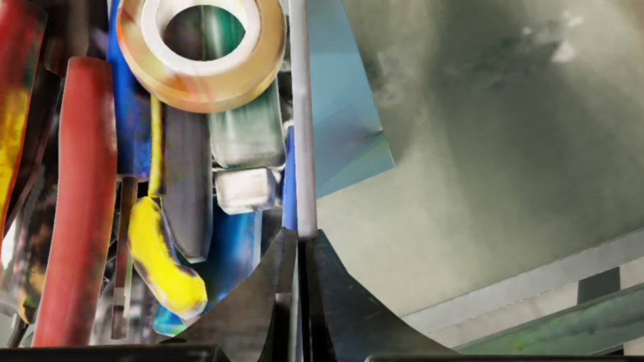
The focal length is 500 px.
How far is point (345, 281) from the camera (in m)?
0.101
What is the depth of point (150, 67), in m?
0.145
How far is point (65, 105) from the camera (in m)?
0.147
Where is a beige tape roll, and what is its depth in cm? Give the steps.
Pixel: (138, 40)
Edge pixels: (124, 56), (283, 56)
Apparent span = 283 - 124 = 159 px
Actual span ~ 4.6 cm
Depth = focal length * actual span / apparent span = 500 * 4.6 / 159 = 14.5 cm
